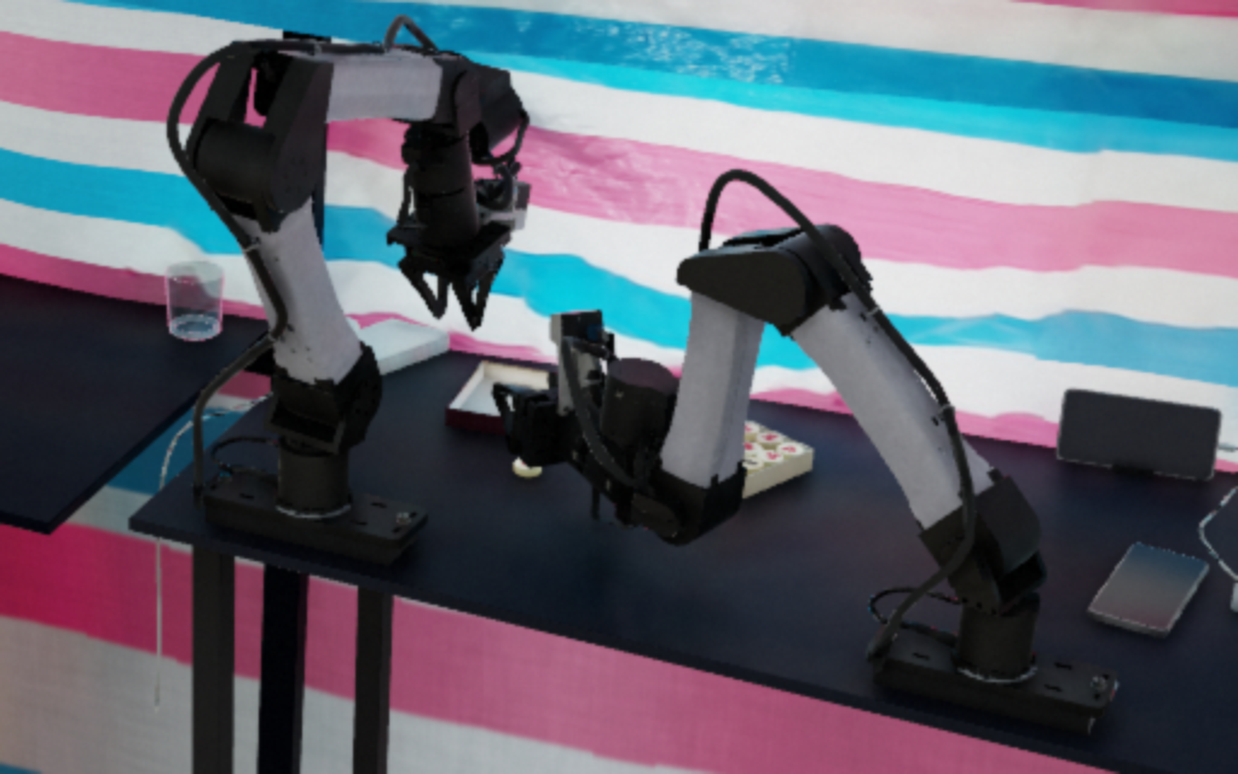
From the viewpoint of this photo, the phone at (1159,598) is eight feet away.
